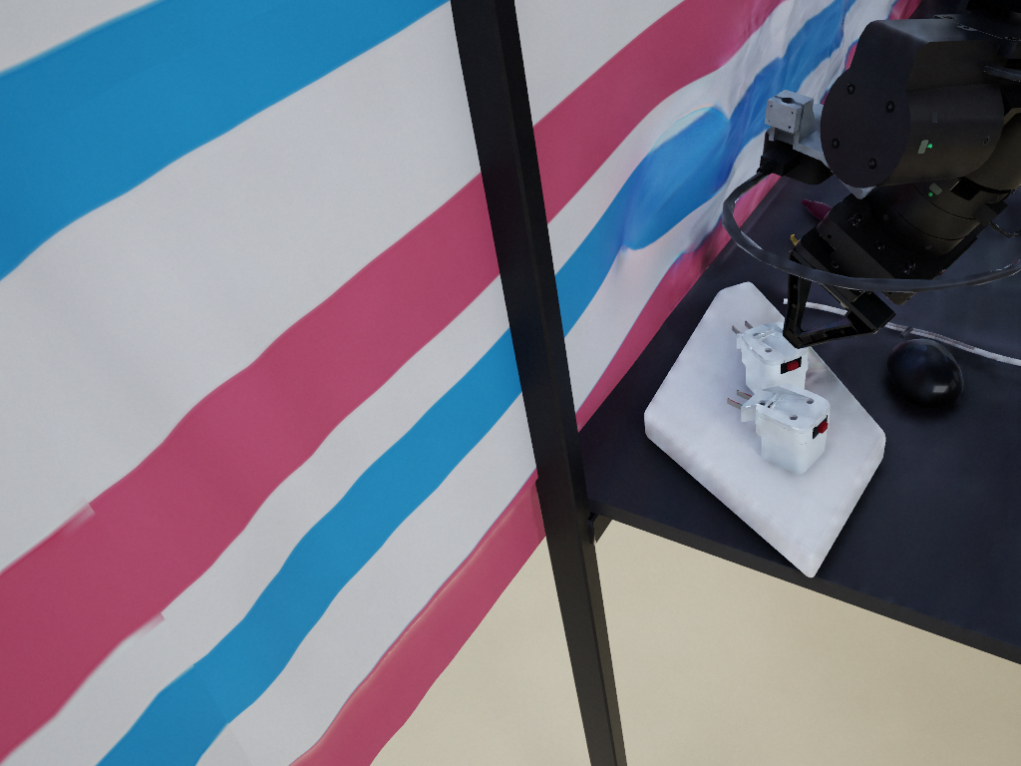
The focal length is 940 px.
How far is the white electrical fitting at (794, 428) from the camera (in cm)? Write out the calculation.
Physical size ≈ 6.6 cm
Edge pixels: (744, 403), (825, 444)
Size in pixels = √((825 − 744)² + (444 − 403)²) = 91 px
Distance from the camera = focal length × physical size ÷ size in pixels = 940 × 6.6 ÷ 91 = 68.2 cm
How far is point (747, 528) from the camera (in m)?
0.710
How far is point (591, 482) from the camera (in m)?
0.771
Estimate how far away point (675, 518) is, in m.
0.728
